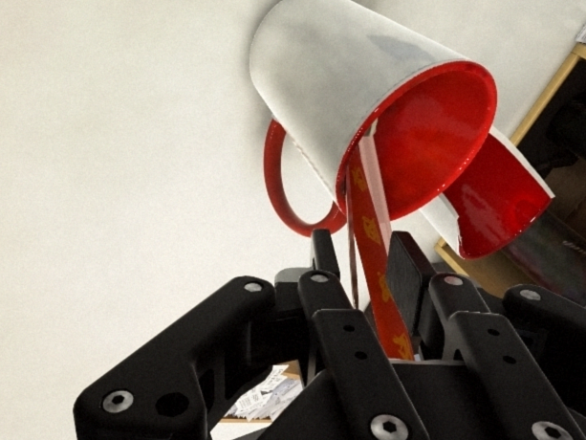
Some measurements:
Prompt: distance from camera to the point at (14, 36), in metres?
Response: 0.199

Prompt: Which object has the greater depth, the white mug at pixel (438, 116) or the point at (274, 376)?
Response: point at (274, 376)

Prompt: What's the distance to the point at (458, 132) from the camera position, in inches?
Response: 9.4

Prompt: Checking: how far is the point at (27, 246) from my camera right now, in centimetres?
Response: 27.9

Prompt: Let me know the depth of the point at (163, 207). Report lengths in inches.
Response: 12.3

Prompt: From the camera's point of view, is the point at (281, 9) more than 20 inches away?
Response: No.

